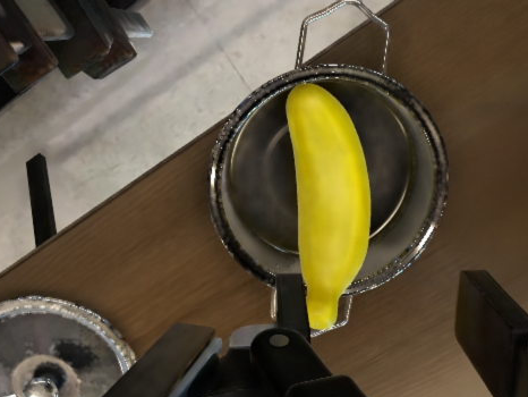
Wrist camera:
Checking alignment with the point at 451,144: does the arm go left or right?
right
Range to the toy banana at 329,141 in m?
~0.234 m
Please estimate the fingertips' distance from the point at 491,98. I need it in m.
~0.136 m
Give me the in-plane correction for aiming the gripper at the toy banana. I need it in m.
left 0.007 m, up 0.033 m
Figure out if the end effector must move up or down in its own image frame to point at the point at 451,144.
up
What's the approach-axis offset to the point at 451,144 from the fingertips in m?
~0.109 m
